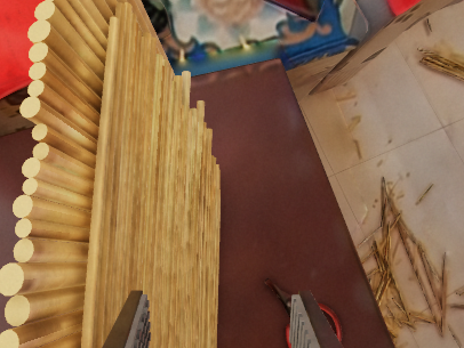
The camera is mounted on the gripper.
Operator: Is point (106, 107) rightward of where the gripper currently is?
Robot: No
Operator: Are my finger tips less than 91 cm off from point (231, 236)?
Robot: Yes
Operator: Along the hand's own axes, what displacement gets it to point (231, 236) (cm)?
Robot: Right: 2.9 cm / down: 17.5 cm / forward: 39.7 cm
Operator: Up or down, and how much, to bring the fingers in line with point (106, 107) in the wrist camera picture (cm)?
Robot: Up: 7.6 cm
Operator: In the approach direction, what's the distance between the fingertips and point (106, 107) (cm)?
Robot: About 9.2 cm
